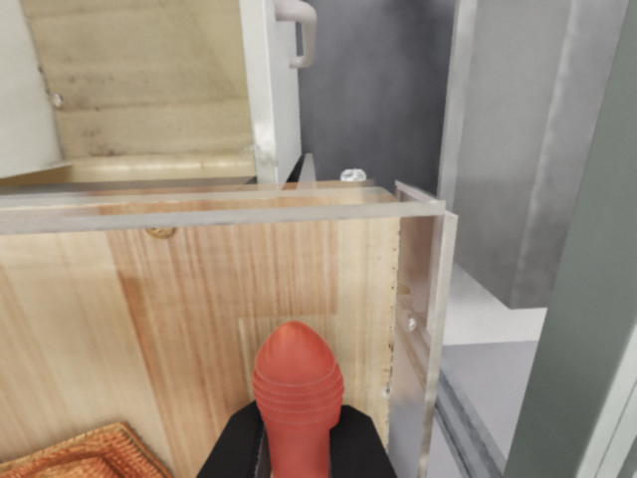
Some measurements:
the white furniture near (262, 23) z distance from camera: 123 mm
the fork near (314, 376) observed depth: 57 mm
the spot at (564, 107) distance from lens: 241 mm
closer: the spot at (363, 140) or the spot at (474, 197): the spot at (474, 197)
